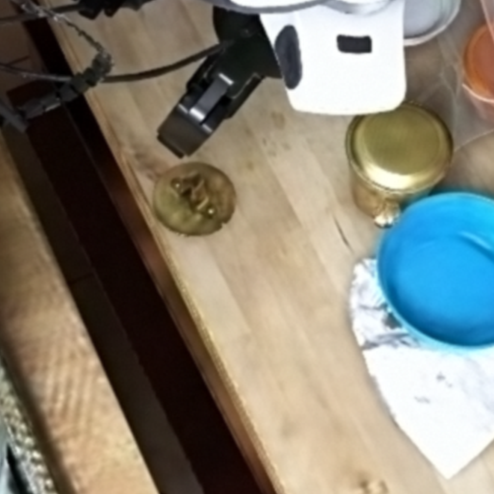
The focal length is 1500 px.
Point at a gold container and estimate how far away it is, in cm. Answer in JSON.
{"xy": [392, 172], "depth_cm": 100.1}
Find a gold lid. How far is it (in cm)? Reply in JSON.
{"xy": [200, 212], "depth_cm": 105.4}
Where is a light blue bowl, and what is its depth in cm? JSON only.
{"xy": [443, 247], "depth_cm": 104.8}
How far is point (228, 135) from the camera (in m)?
1.086
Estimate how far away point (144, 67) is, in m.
1.108
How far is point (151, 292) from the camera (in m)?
1.863
